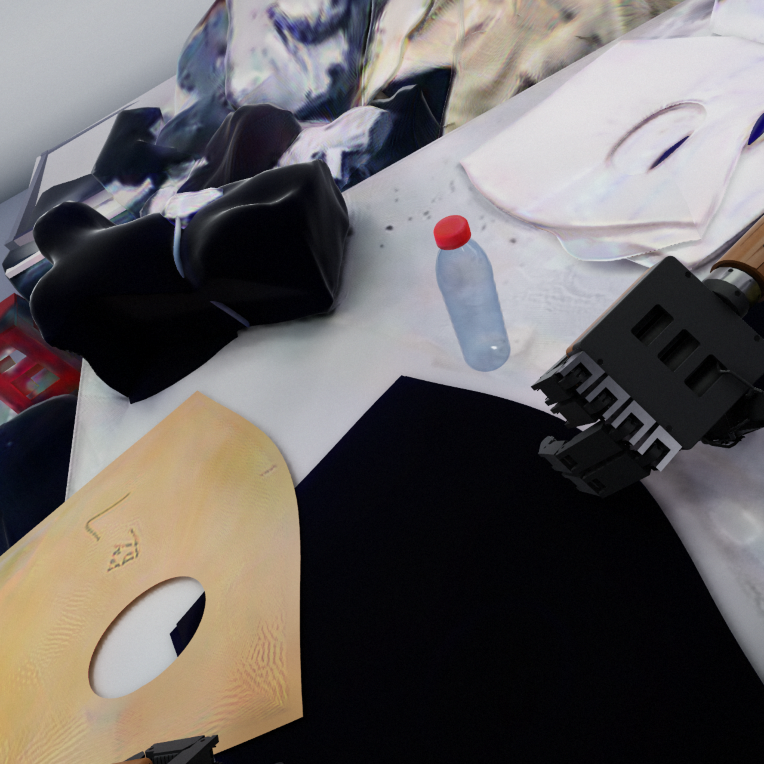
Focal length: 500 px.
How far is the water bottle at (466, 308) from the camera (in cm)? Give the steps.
Real span: about 6.5 cm
Edges: (448, 315), (499, 298)
Apparent span = sqrt((499 - 448)^2 + (315 - 298)^2) = 54 px
Distance from the camera = focal length * real span / apparent span = 500 * 6.5 / 54 = 60.2 cm
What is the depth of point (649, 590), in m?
0.458
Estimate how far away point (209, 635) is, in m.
0.580
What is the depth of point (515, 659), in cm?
46.1
